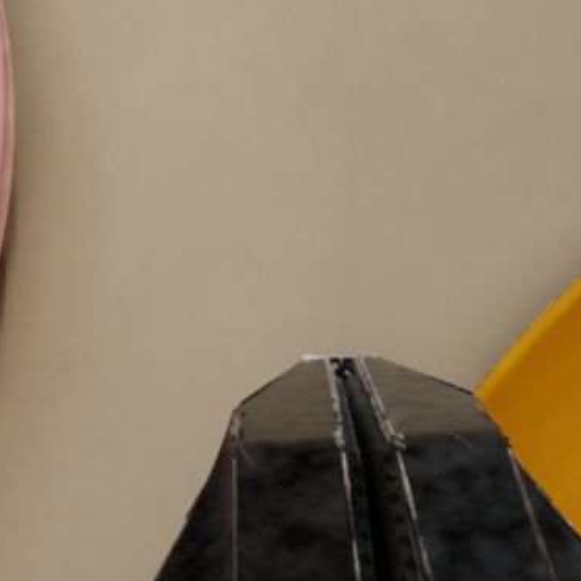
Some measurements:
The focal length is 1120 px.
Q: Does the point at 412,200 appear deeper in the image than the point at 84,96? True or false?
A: false
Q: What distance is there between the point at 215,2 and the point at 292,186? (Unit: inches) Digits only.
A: 1.5
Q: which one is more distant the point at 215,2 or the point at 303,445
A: point at 215,2
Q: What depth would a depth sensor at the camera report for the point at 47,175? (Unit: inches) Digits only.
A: 7.8
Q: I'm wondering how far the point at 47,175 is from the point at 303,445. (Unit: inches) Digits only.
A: 5.3
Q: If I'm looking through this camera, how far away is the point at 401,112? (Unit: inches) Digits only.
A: 6.9
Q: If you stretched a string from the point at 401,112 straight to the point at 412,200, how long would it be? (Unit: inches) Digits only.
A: 0.6
